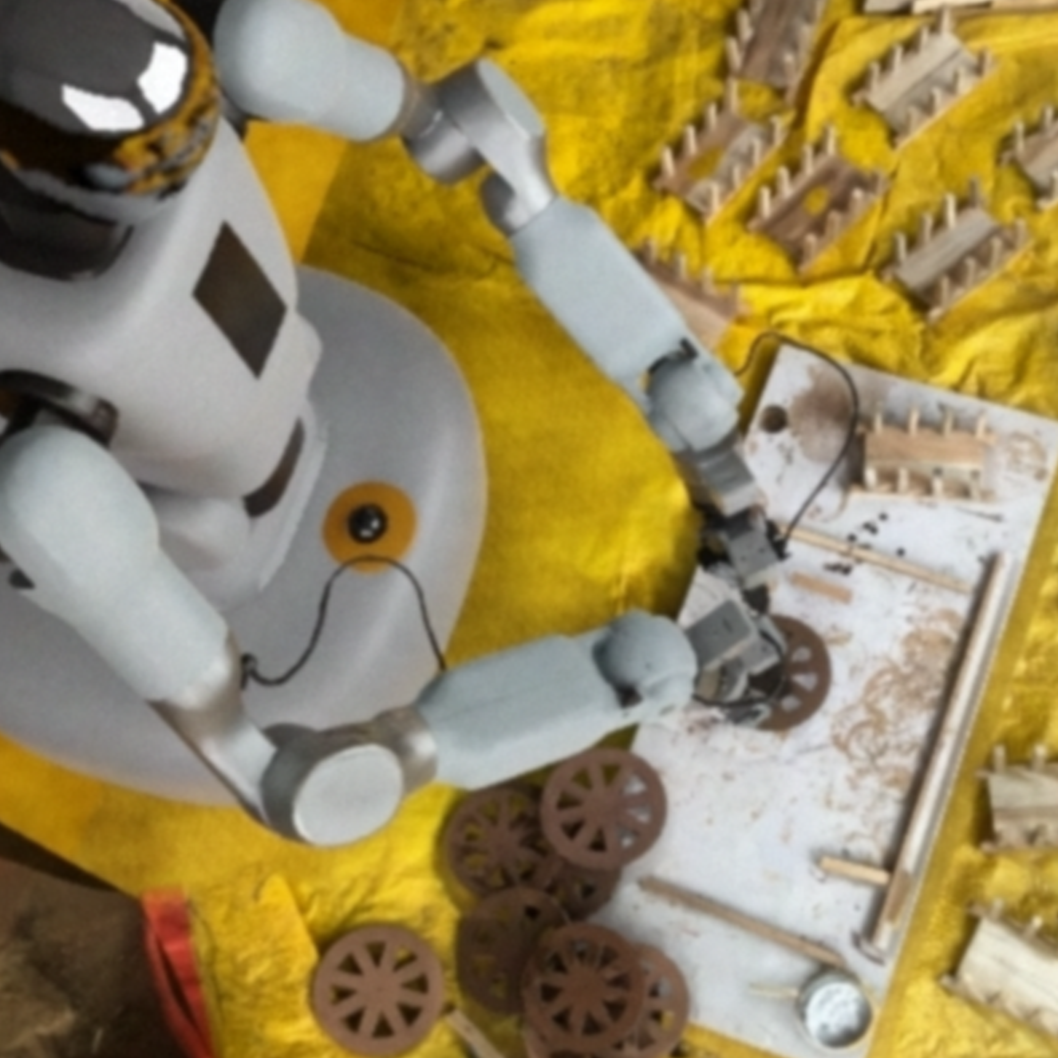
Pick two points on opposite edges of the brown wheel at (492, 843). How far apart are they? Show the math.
True span: about 10.6 cm
Endpoints: (447, 858), (543, 828)
Span in pixels = sqrt((543 - 447)^2 + (858 - 828)^2) = 101 px
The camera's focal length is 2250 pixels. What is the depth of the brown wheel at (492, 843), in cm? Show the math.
Distance = focal length * true span / span in pixels = 2250 * 10.6 / 101 = 236.1 cm
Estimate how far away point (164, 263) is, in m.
1.709
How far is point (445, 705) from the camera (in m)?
1.947
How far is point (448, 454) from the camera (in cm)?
229.2
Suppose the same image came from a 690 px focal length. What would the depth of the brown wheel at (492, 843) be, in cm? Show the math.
Distance = focal length * true span / span in pixels = 690 * 10.6 / 101 = 72.4 cm
